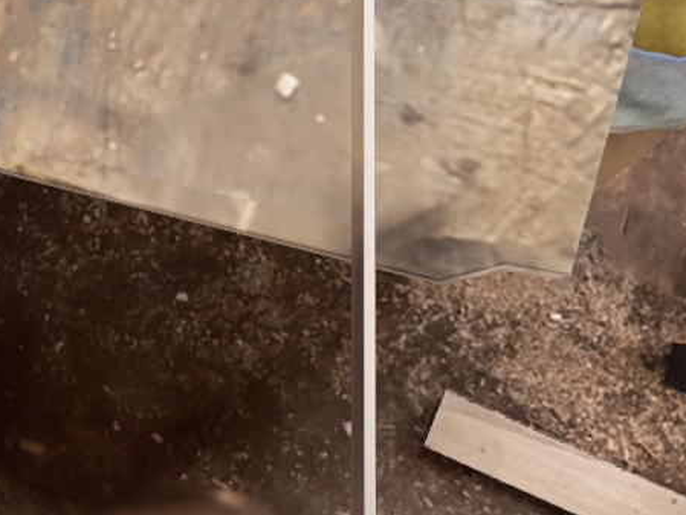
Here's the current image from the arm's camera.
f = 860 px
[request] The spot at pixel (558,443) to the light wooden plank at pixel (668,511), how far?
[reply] about 148 millimeters
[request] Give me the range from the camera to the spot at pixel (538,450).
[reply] about 1061 millimeters
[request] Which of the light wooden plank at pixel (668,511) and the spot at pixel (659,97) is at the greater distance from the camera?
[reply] the light wooden plank at pixel (668,511)
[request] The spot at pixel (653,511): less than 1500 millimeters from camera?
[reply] yes
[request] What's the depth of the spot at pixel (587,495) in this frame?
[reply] about 1051 millimeters
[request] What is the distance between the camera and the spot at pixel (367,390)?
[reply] about 95 millimeters
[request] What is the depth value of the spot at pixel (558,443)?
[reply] about 1058 millimeters
